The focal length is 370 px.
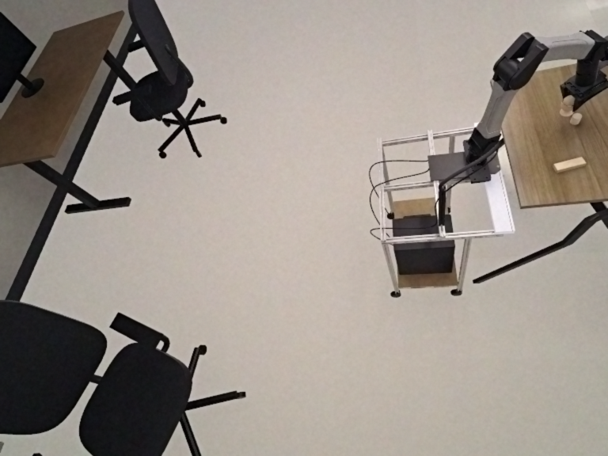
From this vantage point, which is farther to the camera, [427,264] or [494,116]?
[427,264]

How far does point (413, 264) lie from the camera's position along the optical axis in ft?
5.575

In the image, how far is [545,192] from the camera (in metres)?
1.258

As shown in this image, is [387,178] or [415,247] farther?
[387,178]

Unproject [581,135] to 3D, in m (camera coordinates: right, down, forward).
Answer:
(0.997, -0.331, 1.314)

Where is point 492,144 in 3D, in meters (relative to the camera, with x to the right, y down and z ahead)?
(0.651, -0.289, 1.267)

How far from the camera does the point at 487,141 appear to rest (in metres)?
1.258

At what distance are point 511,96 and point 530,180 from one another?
0.334 meters

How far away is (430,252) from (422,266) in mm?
162

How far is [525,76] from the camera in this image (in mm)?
1043

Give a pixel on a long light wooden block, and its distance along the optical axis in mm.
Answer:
[570,163], 1264 mm

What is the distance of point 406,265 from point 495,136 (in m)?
0.701

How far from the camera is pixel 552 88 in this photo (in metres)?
1.443

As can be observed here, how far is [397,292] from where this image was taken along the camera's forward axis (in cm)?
189.9

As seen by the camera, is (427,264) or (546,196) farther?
(427,264)

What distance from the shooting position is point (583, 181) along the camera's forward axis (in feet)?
4.057

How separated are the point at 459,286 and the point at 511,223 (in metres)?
0.571

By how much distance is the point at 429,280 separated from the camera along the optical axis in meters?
1.782
